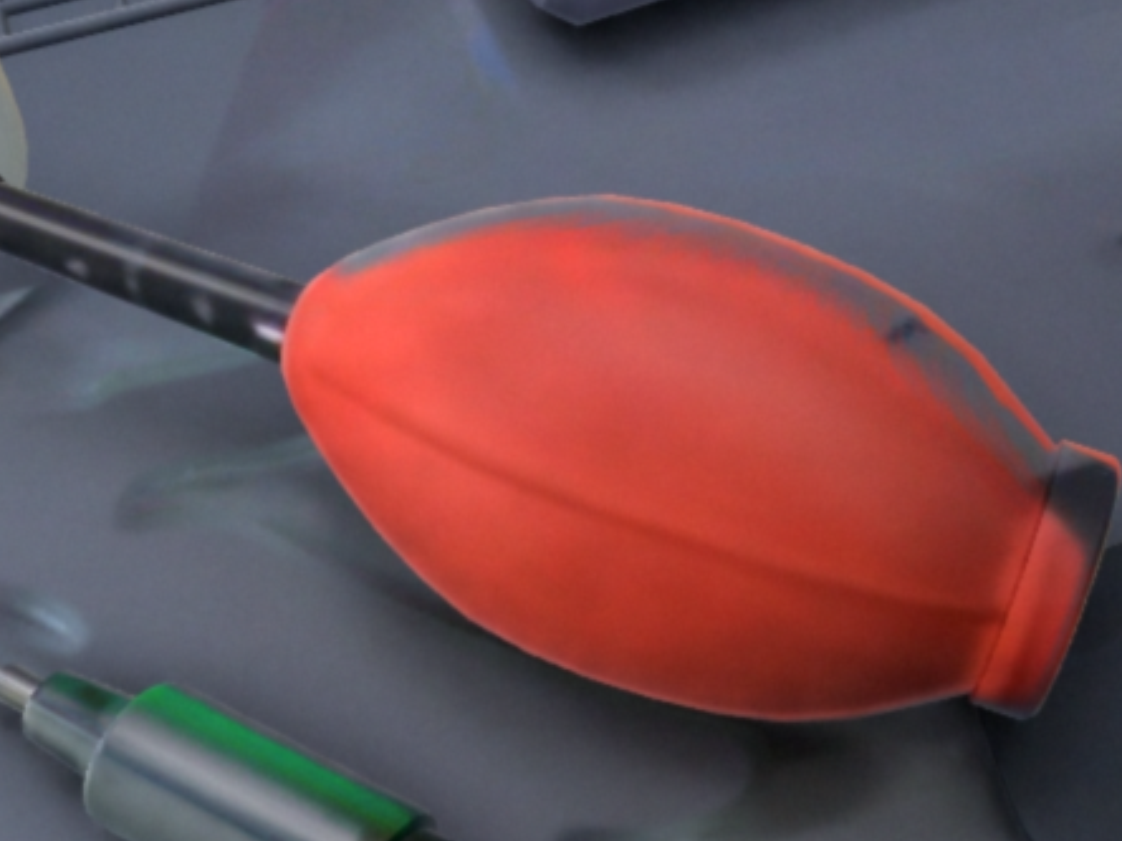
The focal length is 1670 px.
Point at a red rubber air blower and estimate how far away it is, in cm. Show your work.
Position in the image: (539, 460)
Edges: (445, 597), (579, 197)
Size in the image = sqrt((579 - 445)^2 + (597 - 197)^2) = 422 px
True size: about 4.7 cm
Distance = focal length * true size / size in the image = 1670 * 4.7 / 422 = 18.6 cm
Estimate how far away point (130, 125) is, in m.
0.255
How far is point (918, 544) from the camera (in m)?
0.173
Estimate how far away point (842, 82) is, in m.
0.259
